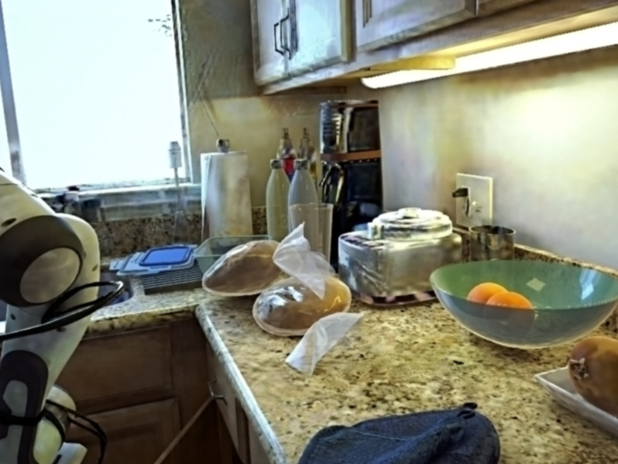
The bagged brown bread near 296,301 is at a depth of 38.8 inches.
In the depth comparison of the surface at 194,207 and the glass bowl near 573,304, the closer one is the glass bowl near 573,304.
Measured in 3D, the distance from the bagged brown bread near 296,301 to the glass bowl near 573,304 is 18.9 inches.
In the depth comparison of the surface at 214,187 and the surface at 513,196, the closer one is the surface at 513,196.
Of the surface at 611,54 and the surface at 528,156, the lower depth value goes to the surface at 611,54.
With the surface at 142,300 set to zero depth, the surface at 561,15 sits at -23.4 inches.
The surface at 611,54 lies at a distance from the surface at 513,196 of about 13.3 inches.
